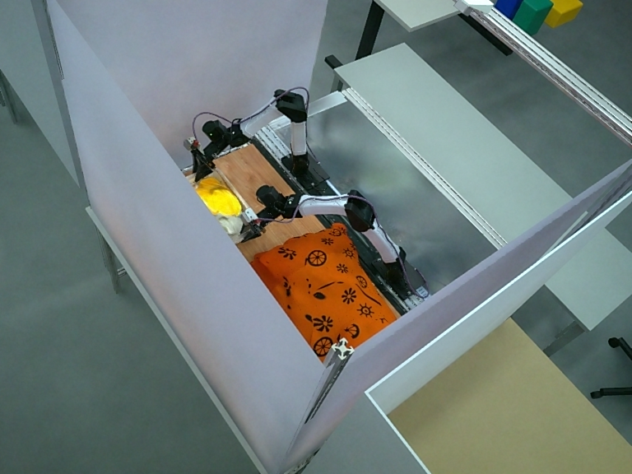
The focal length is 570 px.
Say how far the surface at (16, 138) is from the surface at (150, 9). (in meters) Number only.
1.90

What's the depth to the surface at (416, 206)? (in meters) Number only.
2.45

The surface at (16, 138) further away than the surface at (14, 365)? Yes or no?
yes

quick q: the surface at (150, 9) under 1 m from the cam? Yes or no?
no

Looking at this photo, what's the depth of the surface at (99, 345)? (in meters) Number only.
2.64

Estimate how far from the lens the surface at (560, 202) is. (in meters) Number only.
2.67

